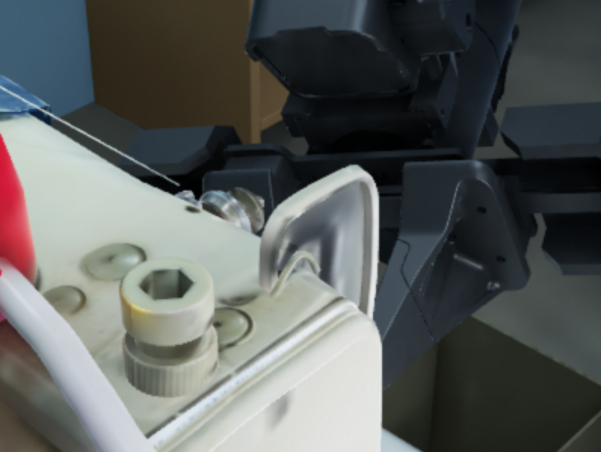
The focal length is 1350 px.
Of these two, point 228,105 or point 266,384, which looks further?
point 228,105

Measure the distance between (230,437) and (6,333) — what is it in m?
0.06

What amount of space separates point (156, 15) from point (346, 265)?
5.868 ft

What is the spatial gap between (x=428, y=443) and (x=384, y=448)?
3.378 ft

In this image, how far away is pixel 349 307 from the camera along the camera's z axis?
313mm

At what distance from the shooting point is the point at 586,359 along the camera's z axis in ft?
5.82

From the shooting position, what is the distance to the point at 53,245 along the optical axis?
331mm

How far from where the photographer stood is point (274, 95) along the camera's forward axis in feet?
6.91

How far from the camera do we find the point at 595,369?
1756mm

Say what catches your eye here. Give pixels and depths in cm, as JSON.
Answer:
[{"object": "beige sewing machine screw", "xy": [171, 287], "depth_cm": 28.7}]

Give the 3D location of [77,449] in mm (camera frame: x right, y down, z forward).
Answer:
(-46, 46, 282)

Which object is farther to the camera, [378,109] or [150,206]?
[378,109]

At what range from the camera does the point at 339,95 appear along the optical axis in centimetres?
46.7

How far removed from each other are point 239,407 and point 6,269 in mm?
56

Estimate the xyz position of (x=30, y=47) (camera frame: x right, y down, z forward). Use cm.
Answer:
(-42.7, -28.2, 215.6)

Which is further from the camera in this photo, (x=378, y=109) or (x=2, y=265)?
(x=378, y=109)

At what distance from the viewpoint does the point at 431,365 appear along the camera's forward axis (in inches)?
59.73

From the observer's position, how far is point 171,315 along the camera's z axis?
0.894 feet
